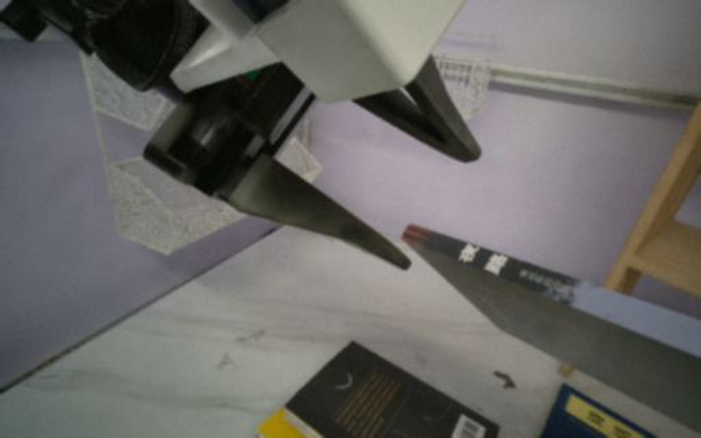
camera-to-pixel (63,155) distance:
17.9 inches
farthest of the dark book at pixel (570,319) and the white mesh basket at pixel (158,112):
the white mesh basket
shallower of pixel (111,175) and pixel (362,434):
pixel (362,434)
pixel (80,362)–the white mesh basket at pixel (158,112) distance:
13.3 inches
